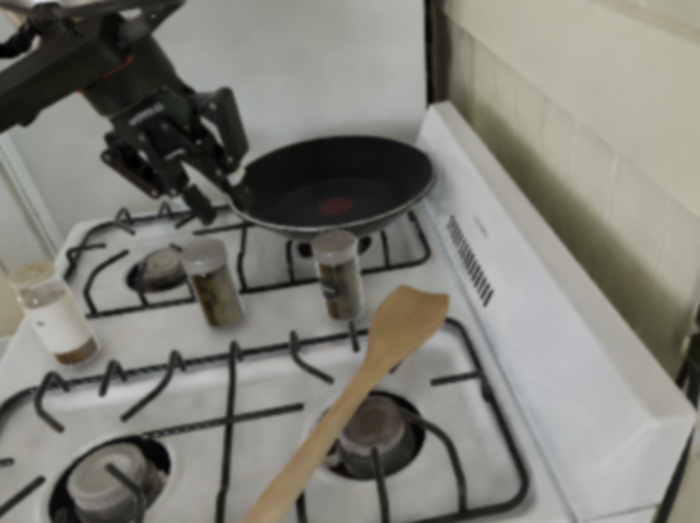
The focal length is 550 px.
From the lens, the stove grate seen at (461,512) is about 16.0 inches away.
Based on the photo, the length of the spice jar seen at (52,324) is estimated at 4.4 inches.
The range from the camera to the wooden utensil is 19.6 inches.
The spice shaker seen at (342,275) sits 21.6 inches from the camera.
